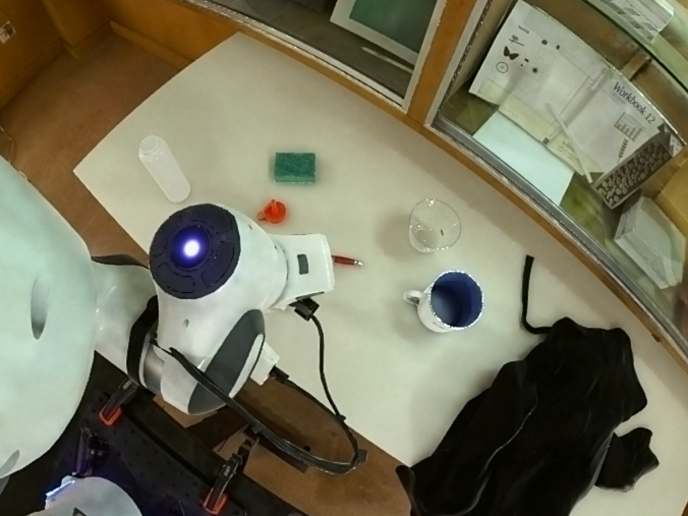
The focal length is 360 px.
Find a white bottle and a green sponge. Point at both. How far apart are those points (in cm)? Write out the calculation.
White bottle: at (159, 164), depth ≈ 51.1 cm
Green sponge: at (296, 168), depth ≈ 67.0 cm
Offset in the image plane ≈ 21.0 cm
Depth offset = 67.0 - 51.1 = 15.9 cm
Straight-line distance = √(offset in the image plane² + depth offset²) = √(21.0² + 15.9²) = 26.3 cm
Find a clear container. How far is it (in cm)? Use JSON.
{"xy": [440, 223], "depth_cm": 67.1}
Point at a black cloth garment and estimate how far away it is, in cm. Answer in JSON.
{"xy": [484, 479], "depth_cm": 52.8}
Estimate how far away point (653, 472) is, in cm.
61.4
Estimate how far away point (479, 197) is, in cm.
73.4
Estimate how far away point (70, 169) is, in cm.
140.4
